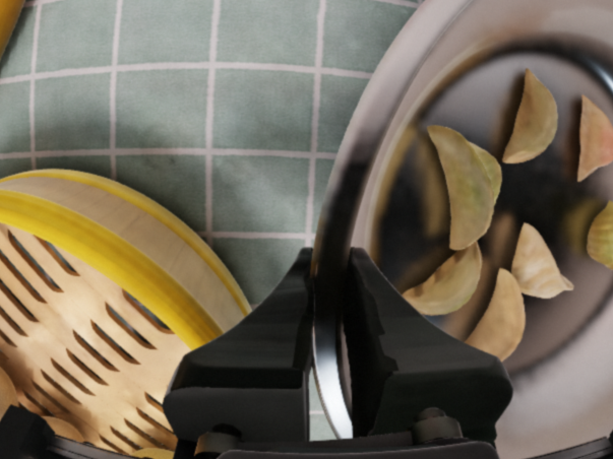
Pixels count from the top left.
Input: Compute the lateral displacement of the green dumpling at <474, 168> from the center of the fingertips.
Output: For the green dumpling at <474, 168>: 5.8 centimeters right.
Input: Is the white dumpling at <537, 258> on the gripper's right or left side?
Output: From what I can see, right.
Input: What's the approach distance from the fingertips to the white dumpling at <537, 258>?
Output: The white dumpling at <537, 258> is 4.2 centimeters ahead.
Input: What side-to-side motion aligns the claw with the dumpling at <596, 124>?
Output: It's 14.9 centimeters right.
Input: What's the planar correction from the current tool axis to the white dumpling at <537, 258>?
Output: The sideways and vertical offset from the gripper's axis to the white dumpling at <537, 258> is 10.6 centimeters right and 2.5 centimeters down.
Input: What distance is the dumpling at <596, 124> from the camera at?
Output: The camera is 16.6 centimeters from the dumpling at <596, 124>.
